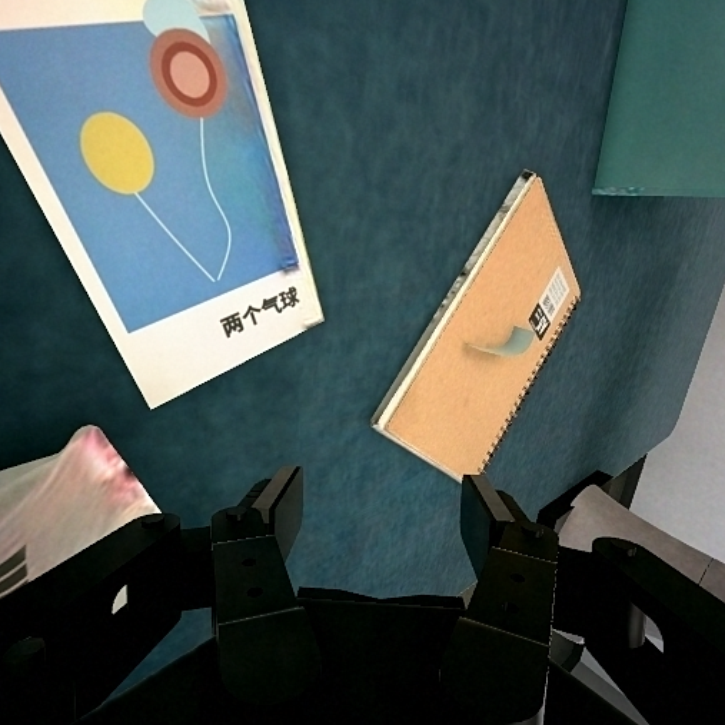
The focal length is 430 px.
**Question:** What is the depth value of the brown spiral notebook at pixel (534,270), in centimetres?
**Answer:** About 34.5 cm

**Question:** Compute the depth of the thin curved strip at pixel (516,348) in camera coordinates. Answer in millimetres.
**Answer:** About 340 mm

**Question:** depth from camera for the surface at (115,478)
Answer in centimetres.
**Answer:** About 16.5 cm

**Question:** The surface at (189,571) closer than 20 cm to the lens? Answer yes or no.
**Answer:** Yes

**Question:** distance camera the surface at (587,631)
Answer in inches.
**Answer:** About 3.8 in

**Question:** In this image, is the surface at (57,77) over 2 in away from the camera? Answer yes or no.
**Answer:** Yes

